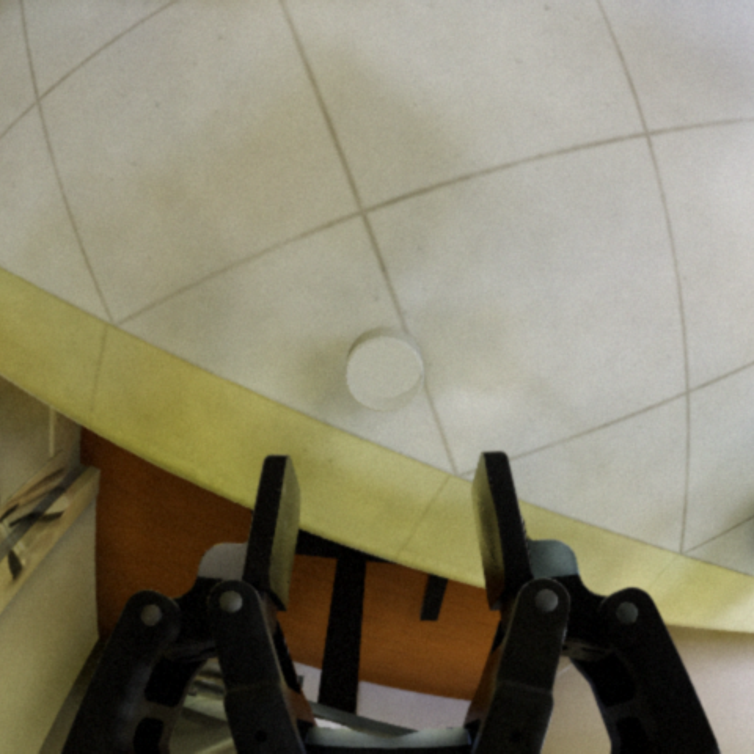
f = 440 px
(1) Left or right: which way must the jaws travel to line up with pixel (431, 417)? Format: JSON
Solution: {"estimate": "right"}
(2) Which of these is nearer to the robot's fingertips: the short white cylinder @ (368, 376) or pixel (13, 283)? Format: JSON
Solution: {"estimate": "short white cylinder @ (368, 376)"}
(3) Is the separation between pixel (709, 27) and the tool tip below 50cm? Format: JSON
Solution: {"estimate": true}
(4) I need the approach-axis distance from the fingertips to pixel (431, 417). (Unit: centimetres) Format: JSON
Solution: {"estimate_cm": 3.7}
